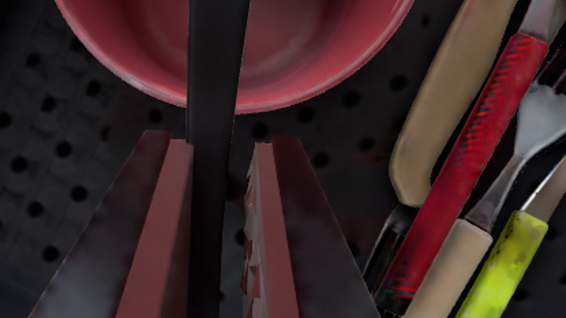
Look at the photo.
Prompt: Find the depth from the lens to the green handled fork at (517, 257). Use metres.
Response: 0.233 m.

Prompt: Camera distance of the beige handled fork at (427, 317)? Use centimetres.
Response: 22.9 cm.

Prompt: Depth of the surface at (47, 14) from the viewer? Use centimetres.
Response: 22.0 cm.

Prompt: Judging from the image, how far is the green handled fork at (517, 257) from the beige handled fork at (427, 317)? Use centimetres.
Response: 4.0 cm.

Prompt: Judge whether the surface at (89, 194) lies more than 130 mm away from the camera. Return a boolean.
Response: True

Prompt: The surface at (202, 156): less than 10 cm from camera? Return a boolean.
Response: True

